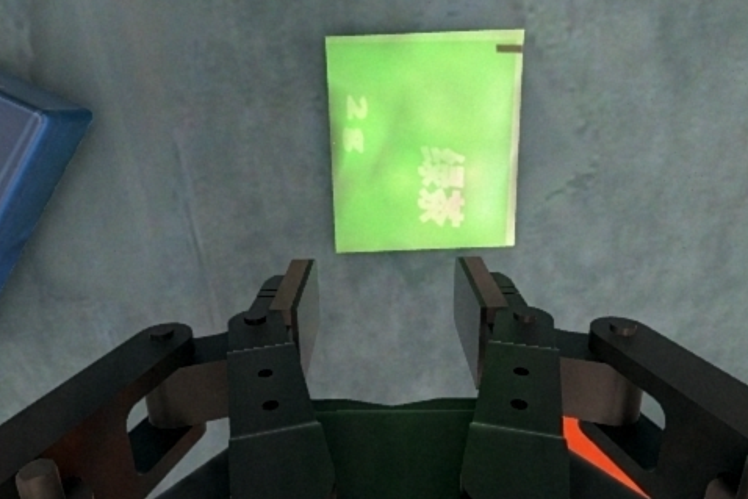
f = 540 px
(1) I'm wondering whether the green packet is less wide than 4 cm.
Solution: No
(2) What is the depth value of the dark blue box near column 21, row 233, in cm?
Solution: 25.1 cm
(3) Distance of the green packet from the lens, in cm?
Solution: 24.6 cm
